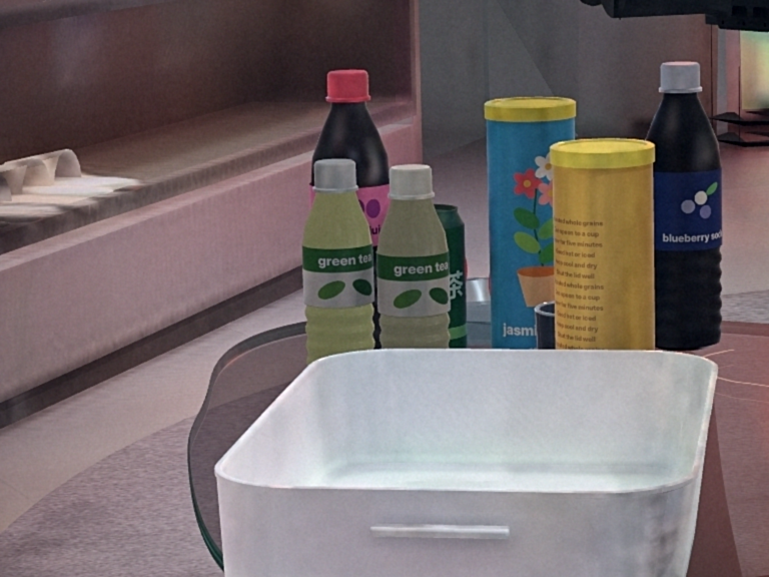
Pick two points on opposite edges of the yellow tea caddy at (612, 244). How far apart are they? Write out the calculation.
Physical size ≈ 6.5 cm
Edges: (553, 244), (653, 244)
Size in pixels = 653 - 553 = 100 px
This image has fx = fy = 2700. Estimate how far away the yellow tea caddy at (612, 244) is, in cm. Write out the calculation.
Depth = focal length · physical size / size in pixels = 2700 · 6.5 / 100 = 175.5 cm
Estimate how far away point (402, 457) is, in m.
1.721
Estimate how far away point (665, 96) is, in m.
2.060
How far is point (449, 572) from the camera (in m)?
1.373
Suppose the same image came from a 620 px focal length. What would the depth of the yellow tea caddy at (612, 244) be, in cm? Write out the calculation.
Depth = focal length · physical size / size in pixels = 620 · 6.5 / 100 = 40.3 cm
